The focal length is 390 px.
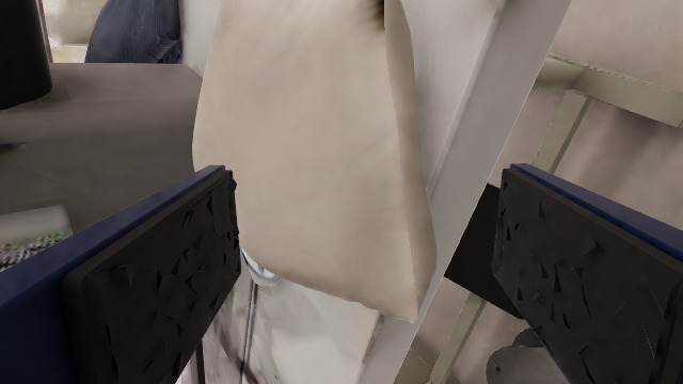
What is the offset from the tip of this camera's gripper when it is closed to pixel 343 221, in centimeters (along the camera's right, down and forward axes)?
(-0.5, 0.2, 3.0)

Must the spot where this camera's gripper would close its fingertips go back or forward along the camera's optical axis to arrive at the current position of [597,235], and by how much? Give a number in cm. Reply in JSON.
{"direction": "back", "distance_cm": 3.8}

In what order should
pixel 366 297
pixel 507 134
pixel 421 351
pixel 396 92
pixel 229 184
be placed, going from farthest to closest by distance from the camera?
pixel 421 351 > pixel 507 134 > pixel 366 297 > pixel 396 92 > pixel 229 184

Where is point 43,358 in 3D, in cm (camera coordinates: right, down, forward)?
(-2.8, 1.6, 3.7)

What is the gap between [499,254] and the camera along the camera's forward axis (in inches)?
3.38

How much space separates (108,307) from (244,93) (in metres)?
0.10

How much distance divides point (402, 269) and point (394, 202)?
2.2cm

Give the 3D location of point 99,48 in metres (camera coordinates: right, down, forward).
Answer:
(-0.220, -0.130, 0.357)

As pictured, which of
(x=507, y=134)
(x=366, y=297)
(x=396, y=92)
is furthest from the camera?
(x=507, y=134)

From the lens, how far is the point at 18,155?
202mm

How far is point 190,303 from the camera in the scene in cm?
6.5

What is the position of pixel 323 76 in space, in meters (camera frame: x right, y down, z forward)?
(-0.005, -0.032, 0.109)

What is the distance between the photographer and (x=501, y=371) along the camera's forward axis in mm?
650

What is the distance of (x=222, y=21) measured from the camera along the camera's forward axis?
0.14 m

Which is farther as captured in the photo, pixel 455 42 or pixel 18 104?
pixel 18 104

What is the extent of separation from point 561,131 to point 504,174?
2.597 ft

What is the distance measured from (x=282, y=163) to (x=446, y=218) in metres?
0.08

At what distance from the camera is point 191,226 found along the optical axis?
0.212ft

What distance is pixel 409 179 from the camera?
115 mm

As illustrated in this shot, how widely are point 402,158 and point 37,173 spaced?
20.8 cm

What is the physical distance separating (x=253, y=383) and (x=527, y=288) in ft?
1.07

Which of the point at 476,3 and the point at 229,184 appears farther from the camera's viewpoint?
the point at 476,3

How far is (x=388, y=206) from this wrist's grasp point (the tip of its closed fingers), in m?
0.03

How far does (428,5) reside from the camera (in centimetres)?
12.9

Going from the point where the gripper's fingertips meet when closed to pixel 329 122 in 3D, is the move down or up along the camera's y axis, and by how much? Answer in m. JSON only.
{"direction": "up", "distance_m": 0.027}

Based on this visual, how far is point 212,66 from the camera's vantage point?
0.467 ft

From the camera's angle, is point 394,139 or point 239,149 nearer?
point 394,139
